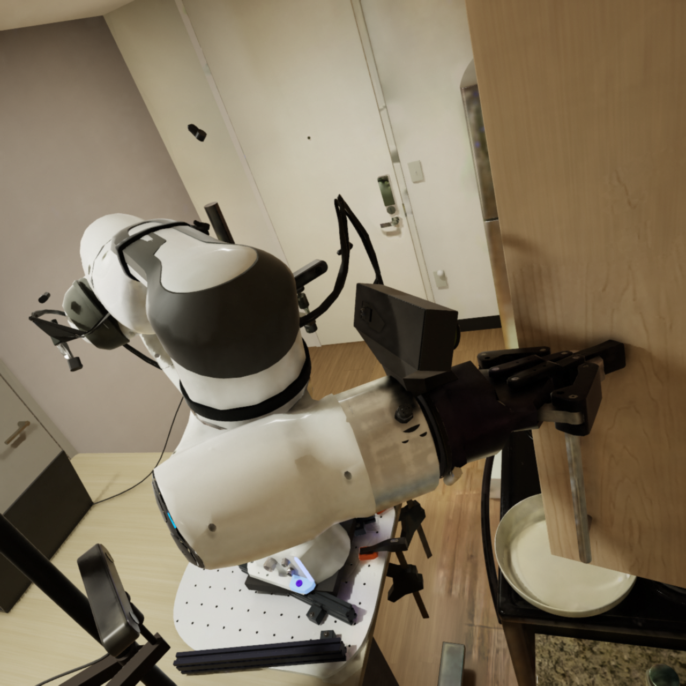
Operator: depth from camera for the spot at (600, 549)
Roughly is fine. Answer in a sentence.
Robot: The camera is separated from the spot at (600, 549) by 57 centimeters.
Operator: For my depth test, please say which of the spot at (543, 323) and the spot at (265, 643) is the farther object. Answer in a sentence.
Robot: In this photo, of the spot at (543, 323) and the spot at (265, 643), the more distant one is the spot at (265, 643).
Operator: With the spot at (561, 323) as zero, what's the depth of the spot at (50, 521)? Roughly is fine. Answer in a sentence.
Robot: The front-to-back separation from the spot at (561, 323) back to the spot at (50, 521) is 93 centimeters.
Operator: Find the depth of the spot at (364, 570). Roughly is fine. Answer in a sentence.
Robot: The depth of the spot at (364, 570) is 104 centimeters.
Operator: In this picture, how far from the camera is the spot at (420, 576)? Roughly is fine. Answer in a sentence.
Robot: From the viewpoint of this photo, the spot at (420, 576) is 110 centimeters away.
